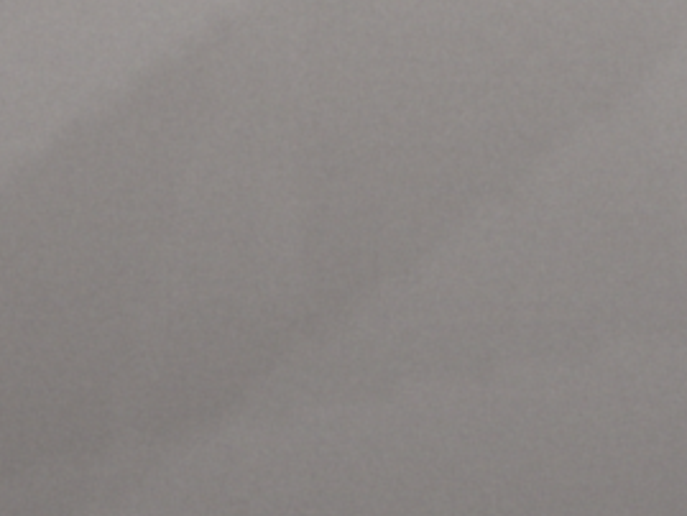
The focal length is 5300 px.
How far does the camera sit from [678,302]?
0.465m

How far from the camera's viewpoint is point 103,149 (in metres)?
0.521

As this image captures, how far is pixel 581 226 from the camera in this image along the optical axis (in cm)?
48.4

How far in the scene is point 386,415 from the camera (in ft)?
1.484

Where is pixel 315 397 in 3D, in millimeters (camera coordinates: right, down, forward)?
(-2, 12, 458)

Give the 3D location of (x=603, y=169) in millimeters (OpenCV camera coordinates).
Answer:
(24, -8, 496)

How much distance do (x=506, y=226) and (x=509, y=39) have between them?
4.8cm

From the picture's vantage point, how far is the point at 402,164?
0.505 m

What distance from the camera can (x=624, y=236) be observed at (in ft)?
1.575

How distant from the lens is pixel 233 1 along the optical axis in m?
0.554

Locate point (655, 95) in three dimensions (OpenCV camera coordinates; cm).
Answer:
(3.0, -1.6, 51.1)

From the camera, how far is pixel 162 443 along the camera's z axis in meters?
0.454

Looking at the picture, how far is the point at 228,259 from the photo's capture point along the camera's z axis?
1.607 feet
